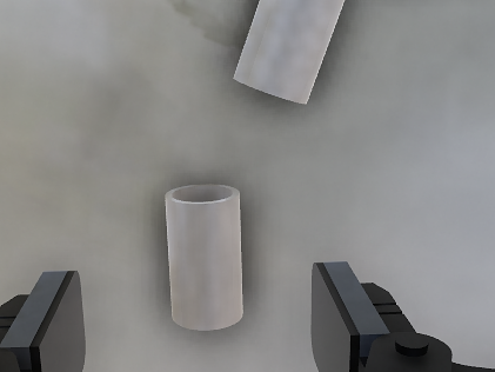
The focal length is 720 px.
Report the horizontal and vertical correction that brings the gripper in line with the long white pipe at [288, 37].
2.1 cm to the right, 5.5 cm up.
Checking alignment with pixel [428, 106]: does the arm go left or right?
Right.
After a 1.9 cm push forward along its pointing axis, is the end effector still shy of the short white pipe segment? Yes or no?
Yes.
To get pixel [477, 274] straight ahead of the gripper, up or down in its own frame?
Down.
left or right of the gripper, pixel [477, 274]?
Right.
